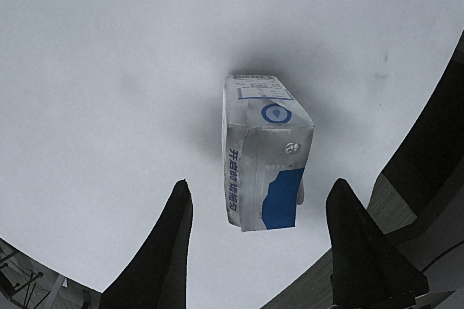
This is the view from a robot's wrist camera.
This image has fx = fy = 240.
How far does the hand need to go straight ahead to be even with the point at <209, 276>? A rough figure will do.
0.02 m
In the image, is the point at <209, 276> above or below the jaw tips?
below
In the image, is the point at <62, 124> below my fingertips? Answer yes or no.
no
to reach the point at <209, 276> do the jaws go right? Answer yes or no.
no
